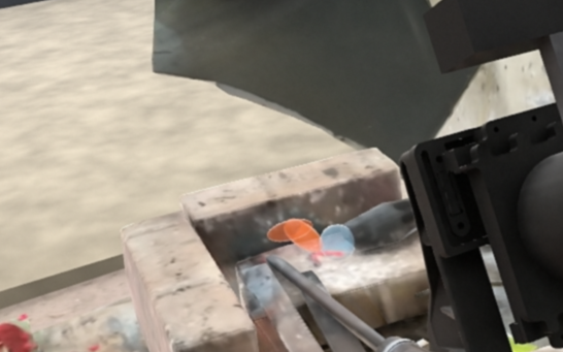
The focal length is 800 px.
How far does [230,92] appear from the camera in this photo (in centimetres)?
90.4

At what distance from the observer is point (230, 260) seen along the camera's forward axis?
2.346 ft

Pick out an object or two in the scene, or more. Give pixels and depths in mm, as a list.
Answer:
- dark body panel (329, 45): 921 mm
- brick (168, 264): 626 mm

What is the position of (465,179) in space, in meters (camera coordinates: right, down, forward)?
(0.080, 0.002, 0.351)

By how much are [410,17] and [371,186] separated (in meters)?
0.291

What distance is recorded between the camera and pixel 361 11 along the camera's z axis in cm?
92.8

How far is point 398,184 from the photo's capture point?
753mm

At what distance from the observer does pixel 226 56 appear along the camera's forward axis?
2.986 feet

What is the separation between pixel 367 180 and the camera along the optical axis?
738 mm

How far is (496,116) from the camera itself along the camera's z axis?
0.960m

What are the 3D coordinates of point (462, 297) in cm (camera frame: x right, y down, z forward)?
(7.8, 5.3, 34.5)

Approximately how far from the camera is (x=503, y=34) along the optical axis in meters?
0.310

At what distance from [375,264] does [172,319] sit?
0.659 feet

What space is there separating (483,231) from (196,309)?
27.3cm
